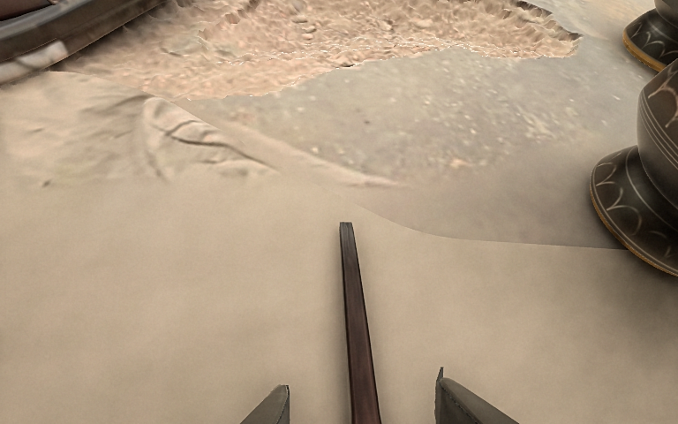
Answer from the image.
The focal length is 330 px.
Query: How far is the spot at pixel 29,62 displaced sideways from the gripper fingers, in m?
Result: 0.158 metres left.
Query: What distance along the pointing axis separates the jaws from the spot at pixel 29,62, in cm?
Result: 9.7 centimetres.
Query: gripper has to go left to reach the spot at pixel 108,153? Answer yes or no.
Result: Yes.
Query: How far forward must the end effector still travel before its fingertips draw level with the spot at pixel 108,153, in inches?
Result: 2.9 inches.
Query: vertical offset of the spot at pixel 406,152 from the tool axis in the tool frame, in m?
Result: 0.063 metres up.
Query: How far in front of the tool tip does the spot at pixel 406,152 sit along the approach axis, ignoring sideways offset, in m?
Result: 0.100 metres.
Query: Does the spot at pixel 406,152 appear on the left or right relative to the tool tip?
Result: Right.
